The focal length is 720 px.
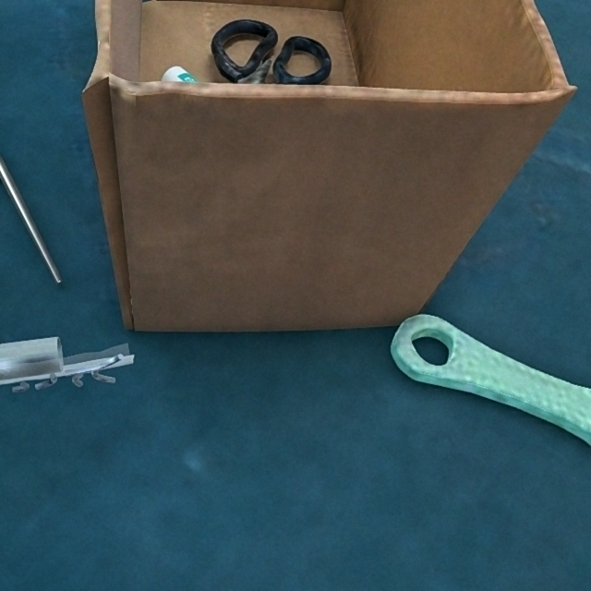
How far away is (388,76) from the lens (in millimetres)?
357

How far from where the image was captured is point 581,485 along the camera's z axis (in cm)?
28.4

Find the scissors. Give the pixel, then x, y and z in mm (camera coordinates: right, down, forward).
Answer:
[256, 71], at (-20, -117, 376)

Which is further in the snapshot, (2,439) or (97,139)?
(2,439)

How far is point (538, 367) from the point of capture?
1.028 ft

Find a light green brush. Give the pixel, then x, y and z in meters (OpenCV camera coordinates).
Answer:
(498, 379), at (0.083, 0.035, 0.297)

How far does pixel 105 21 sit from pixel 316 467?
0.565ft

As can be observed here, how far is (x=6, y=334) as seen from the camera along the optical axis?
0.295m

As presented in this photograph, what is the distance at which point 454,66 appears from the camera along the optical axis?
288mm

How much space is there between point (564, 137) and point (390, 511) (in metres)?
0.243

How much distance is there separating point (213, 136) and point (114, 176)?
0.038m

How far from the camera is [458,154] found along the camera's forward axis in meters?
0.226

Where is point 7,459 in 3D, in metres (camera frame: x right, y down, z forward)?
(-0.106, 0.060, 0.266)

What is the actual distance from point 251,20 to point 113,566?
0.973ft

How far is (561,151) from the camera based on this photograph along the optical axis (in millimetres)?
395

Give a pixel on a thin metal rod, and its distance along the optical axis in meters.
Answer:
(38,242), 0.317 meters

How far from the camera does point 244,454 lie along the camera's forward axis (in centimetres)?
27.6

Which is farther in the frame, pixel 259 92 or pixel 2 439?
pixel 2 439

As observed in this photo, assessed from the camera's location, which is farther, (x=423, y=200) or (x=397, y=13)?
(x=397, y=13)

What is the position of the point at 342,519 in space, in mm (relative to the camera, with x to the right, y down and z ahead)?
(17, 83, 266)
